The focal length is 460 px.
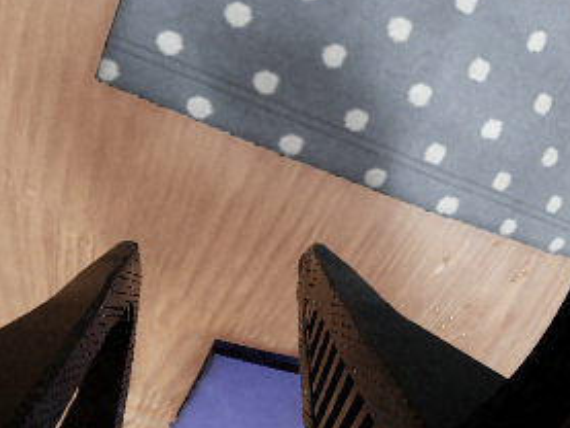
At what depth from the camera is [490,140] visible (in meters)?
0.17

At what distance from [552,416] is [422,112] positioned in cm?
16.0

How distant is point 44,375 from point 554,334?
5.4cm

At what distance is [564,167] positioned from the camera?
182 mm

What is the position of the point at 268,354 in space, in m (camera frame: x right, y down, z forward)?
(-0.006, 0.072, 0.230)

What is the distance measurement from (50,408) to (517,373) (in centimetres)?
5.3

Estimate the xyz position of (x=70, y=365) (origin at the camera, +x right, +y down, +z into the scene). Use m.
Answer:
(-0.028, 0.022, 0.056)

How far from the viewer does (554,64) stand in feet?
0.52

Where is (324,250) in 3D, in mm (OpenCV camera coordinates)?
(9, 8, 103)

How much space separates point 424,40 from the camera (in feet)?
0.49

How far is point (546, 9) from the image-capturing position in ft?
0.48

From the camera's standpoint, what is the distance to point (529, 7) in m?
0.14

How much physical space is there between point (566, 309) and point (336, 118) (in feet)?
0.50

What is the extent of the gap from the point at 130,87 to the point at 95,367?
0.334 feet

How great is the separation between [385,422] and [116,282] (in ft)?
0.17

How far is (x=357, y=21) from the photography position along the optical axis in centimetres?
14.5

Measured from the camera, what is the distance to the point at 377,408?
2.31 inches

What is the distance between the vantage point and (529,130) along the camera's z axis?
0.562ft
